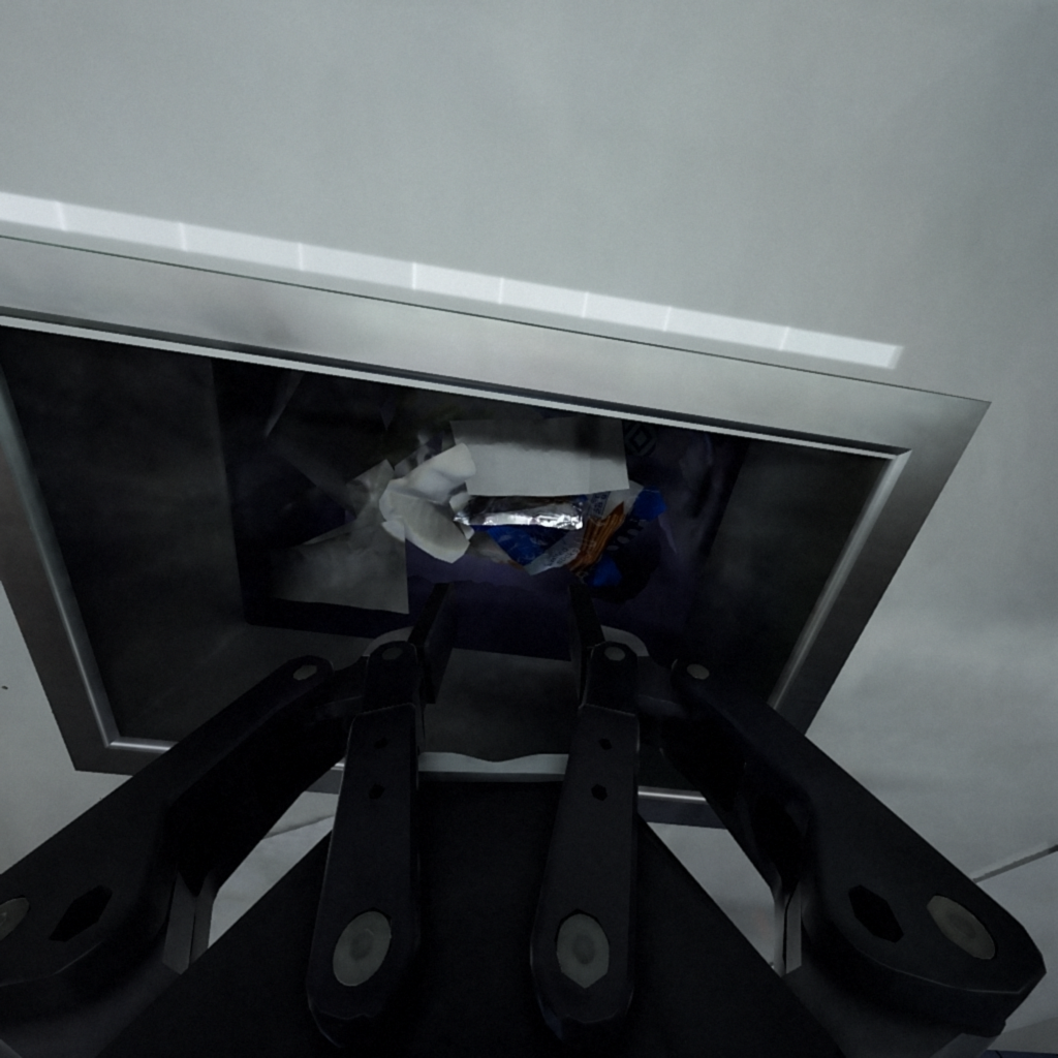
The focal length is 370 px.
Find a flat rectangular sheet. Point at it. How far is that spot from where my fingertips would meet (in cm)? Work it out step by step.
Where the fingertips would meet: at (511, 604), depth ≈ 14.3 cm
Flat rectangular sheet: at (580, 459), depth ≈ 25.0 cm
Forward = object depth - fingertip depth = 25.0 - 14.3 = 10.7 cm
Right of the fingertips ≈ 4.1 cm
Down from the fingertips ≈ -7.5 cm
Distance = √(forward² + right² + down²) = √(10.7² + 4.1² + (-7.5)²) = 13.7 cm
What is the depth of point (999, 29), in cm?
7.9
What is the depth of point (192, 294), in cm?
9.4
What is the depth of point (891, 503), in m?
0.114
